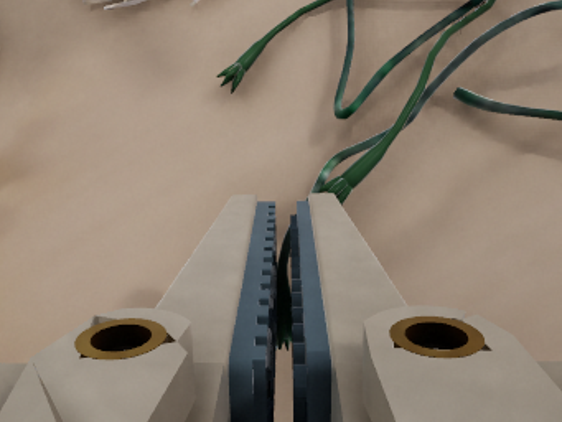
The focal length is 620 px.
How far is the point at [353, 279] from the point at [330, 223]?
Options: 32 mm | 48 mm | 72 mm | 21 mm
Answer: 21 mm
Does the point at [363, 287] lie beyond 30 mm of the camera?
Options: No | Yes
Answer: Yes
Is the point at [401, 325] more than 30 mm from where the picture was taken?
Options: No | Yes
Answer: Yes
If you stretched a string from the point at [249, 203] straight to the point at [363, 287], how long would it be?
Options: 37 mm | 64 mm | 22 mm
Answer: 37 mm
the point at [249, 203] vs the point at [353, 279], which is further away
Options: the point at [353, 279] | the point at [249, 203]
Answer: the point at [249, 203]
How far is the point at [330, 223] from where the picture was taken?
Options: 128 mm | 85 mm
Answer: 85 mm
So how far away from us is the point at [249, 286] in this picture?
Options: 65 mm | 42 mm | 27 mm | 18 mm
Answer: 65 mm
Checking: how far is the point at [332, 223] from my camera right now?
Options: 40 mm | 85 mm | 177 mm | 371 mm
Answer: 85 mm
